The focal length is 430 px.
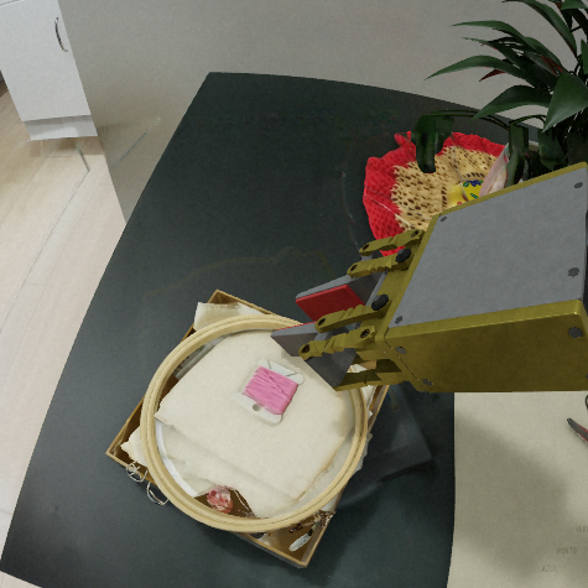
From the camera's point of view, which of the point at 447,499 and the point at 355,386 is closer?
the point at 355,386

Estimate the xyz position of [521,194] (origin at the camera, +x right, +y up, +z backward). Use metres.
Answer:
(0.106, 0.048, -0.182)

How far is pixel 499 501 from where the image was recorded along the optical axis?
31.3 centimetres

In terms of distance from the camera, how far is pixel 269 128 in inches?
23.16

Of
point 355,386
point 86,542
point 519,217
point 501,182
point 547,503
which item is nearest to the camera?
point 519,217

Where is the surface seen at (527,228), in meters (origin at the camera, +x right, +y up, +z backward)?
(0.097, 0.029, -0.162)

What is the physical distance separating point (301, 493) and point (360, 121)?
0.535 m

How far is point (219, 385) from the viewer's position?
299 millimetres

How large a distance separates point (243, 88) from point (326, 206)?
0.308 m

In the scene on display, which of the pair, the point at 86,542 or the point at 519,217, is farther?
the point at 86,542

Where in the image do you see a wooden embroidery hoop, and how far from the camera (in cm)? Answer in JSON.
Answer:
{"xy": [159, 474], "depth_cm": 25.4}

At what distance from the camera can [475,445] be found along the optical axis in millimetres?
342

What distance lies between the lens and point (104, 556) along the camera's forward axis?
0.263m

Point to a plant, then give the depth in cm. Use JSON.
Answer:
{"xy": [576, 97], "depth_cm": 29.9}

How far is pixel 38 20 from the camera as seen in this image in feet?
3.764

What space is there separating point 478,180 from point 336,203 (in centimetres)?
21.8

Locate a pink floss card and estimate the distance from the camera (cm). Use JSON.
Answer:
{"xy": [265, 390], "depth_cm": 29.3}

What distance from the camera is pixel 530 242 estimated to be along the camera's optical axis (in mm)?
155

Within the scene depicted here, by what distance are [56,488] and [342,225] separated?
0.388m

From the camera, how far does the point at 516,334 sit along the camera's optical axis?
0.450 feet
